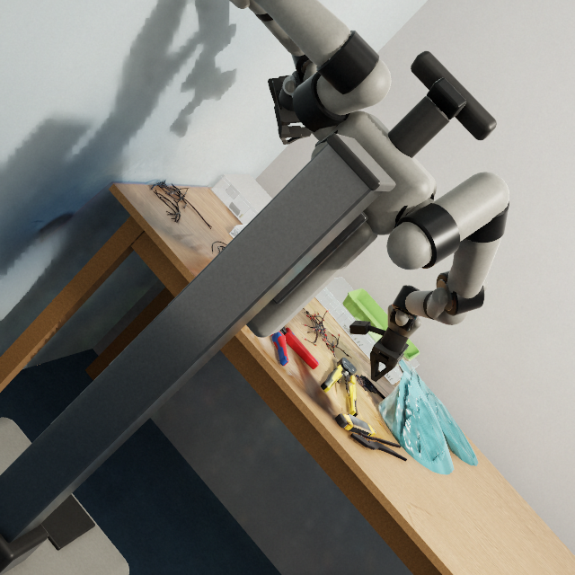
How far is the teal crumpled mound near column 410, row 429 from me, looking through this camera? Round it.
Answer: 2.1 meters
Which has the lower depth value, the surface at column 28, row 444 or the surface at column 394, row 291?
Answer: the surface at column 28, row 444
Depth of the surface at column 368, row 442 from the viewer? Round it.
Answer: 1.9 meters
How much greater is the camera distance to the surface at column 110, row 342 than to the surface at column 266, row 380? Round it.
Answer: 1.0 meters
